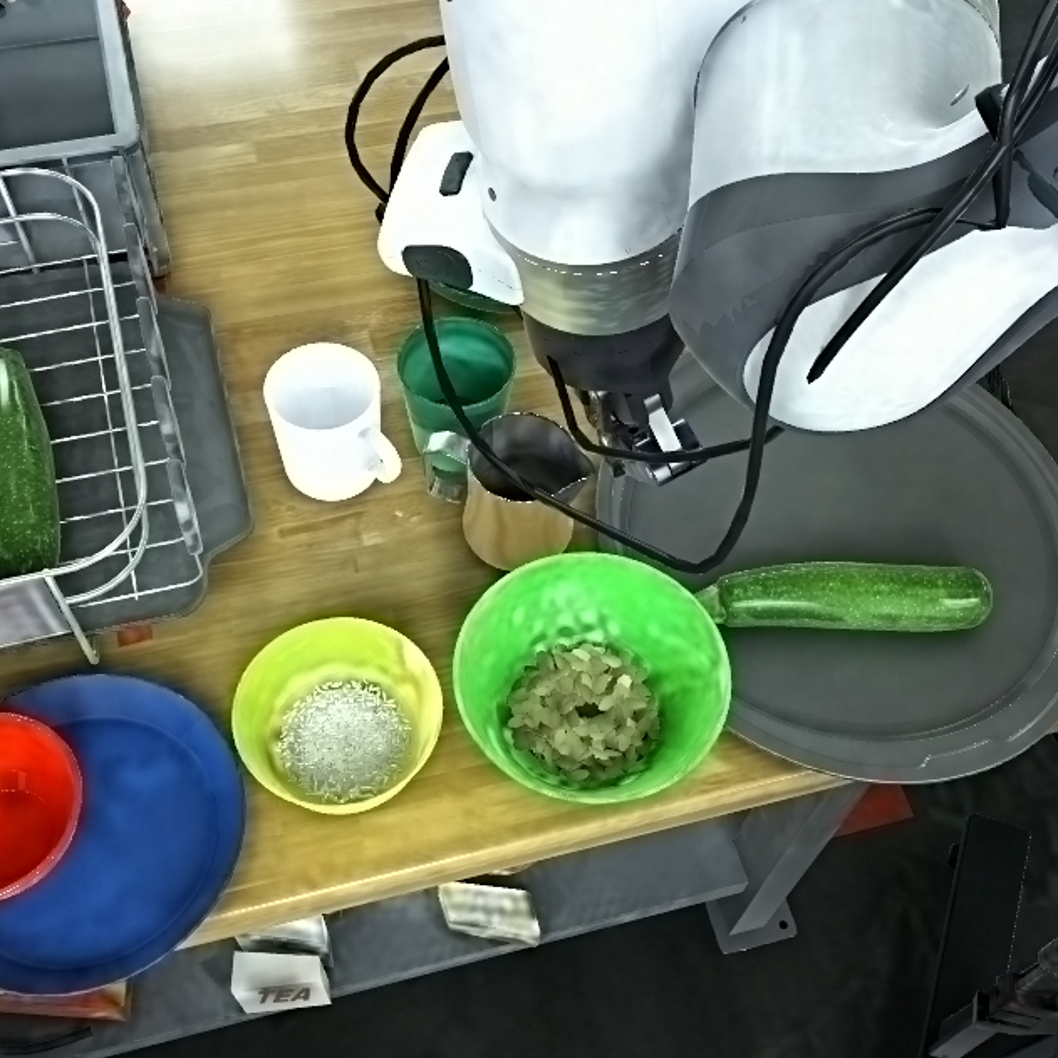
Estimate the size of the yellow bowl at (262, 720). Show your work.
Real size ≈ 11.8 cm
Edge pixels: (264, 786), (409, 640)
Size in pixels = sqrt((409 - 264)^2 + (786 - 640)^2) = 206 px
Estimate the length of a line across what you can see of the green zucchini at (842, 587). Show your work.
Real size ≈ 4.2 cm
Edge pixels: (841, 628), (843, 561)
Size in pixels = sqrt((843 - 841)^2 + (628 - 561)^2) = 67 px
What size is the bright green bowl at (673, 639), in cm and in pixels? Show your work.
Real size ≈ 15.9 cm
Edge pixels: (452, 677), (730, 677)
Size in pixels = 730 - 452 = 278 px
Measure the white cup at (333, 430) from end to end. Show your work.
Real size ≈ 10.3 cm
Edge pixels: (308, 344), (353, 496)
Size in pixels = sqrt((353 - 308)^2 + (496 - 344)^2) = 159 px
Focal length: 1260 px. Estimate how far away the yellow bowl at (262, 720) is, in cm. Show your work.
Distance from the camera = focal length * real size / size in pixels = 1260 * 11.8 / 206 = 72.2 cm
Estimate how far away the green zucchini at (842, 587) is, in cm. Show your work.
Distance from the camera = focal length * real size / size in pixels = 1260 * 4.2 / 67 = 79.0 cm
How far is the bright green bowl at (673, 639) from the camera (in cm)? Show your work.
Distance from the camera = focal length * real size / size in pixels = 1260 * 15.9 / 278 = 72.1 cm
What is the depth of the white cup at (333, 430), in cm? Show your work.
Distance from the camera = focal length * real size / size in pixels = 1260 * 10.3 / 159 = 81.6 cm
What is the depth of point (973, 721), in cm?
78.2
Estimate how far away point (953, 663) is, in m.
0.81
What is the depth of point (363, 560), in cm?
82.5
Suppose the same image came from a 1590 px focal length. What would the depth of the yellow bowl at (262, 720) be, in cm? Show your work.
Distance from the camera = focal length * real size / size in pixels = 1590 * 11.8 / 206 = 91.1 cm
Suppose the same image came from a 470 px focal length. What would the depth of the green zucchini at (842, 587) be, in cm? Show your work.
Distance from the camera = focal length * real size / size in pixels = 470 * 4.2 / 67 = 29.5 cm
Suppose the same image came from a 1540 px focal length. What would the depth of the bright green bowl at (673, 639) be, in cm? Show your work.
Distance from the camera = focal length * real size / size in pixels = 1540 * 15.9 / 278 = 88.1 cm
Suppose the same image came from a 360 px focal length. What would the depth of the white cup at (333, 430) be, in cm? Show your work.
Distance from the camera = focal length * real size / size in pixels = 360 * 10.3 / 159 = 23.3 cm
